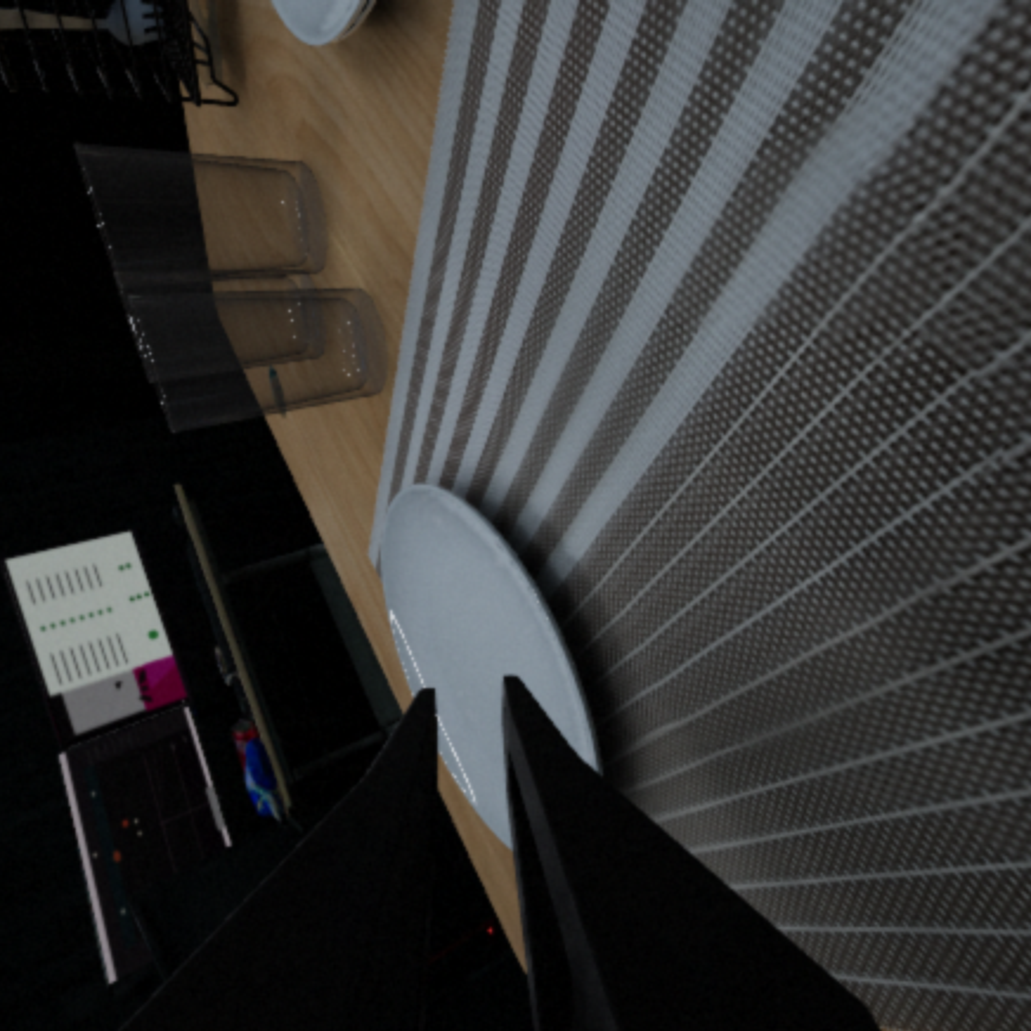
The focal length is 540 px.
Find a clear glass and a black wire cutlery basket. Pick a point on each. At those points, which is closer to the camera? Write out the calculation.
Clear glass: at (294, 365), depth ≈ 26.0 cm
Black wire cutlery basket: at (197, 46), depth ≈ 37.8 cm
Comparison: 26.0 < 37.8
Answer: clear glass
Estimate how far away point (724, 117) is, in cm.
11.0
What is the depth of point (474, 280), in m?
0.199
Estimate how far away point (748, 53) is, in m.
0.103
